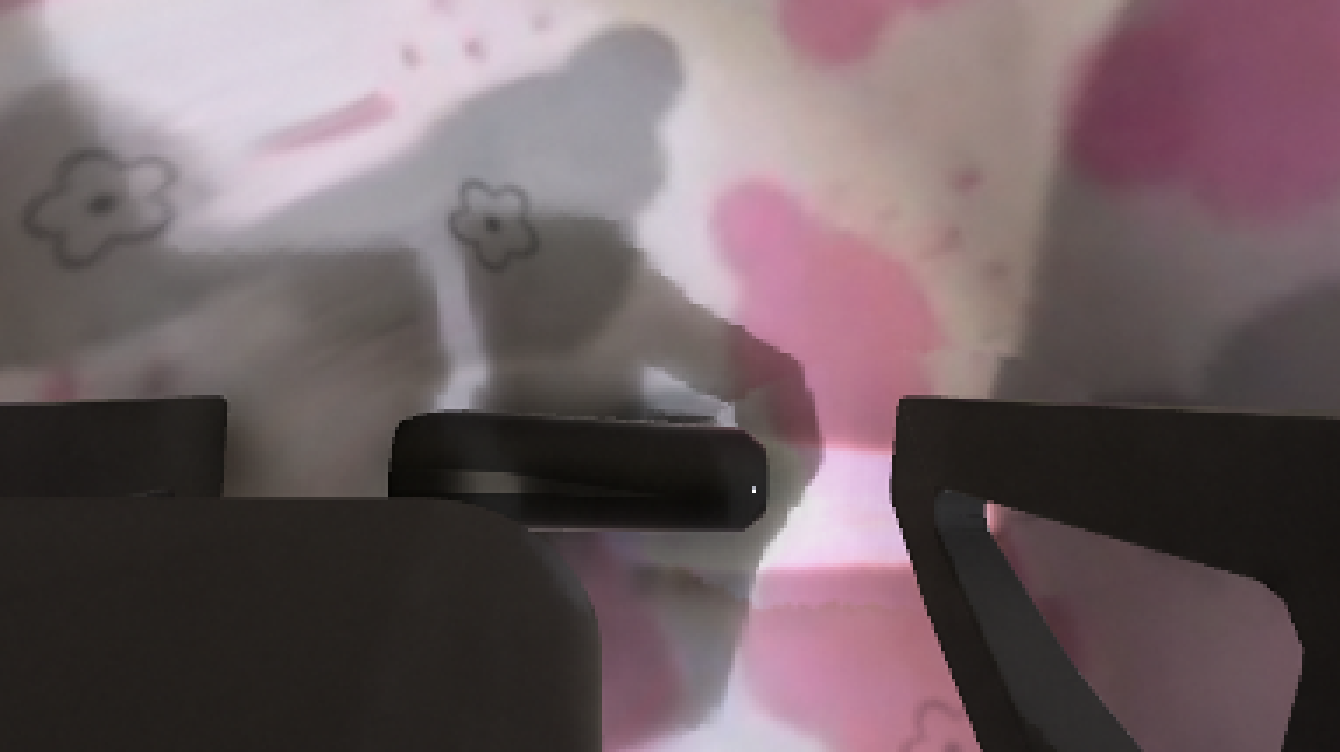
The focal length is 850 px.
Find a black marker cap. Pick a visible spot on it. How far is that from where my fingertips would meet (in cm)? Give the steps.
Where the fingertips would meet: pixel (563, 446), depth ≈ 10.9 cm
Black marker cap: pixel (488, 456), depth ≈ 11.1 cm
Ahead = object depth − fingertip depth = 11.1 − 10.9 = 0.2 cm
Right of the fingertips ≈ -1.0 cm
Down from the fingertips ≈ 0.2 cm
Total distance = √(ahead² + right² + down²) = √(0.2² + (-1.0)² + 0.2²) = 1.0 cm
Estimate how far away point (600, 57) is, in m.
0.13
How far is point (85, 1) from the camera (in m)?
0.12
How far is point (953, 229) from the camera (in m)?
0.12
